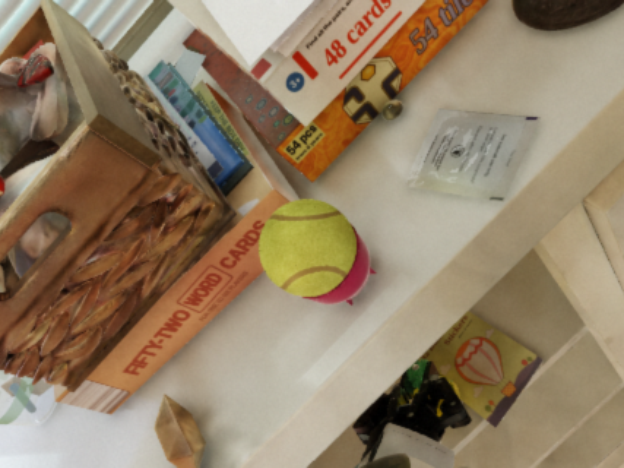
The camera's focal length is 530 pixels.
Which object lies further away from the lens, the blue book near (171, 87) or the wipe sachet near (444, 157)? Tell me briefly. The blue book sits farther back.
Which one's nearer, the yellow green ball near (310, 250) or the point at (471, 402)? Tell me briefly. That would be the yellow green ball near (310, 250).
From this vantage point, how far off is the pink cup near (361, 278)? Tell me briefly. Estimated at 34.6 centimeters.
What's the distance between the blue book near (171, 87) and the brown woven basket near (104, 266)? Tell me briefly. My estimate is 26.5 centimeters.
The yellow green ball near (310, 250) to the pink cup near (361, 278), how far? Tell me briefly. About 5.1 centimeters, straight-line.
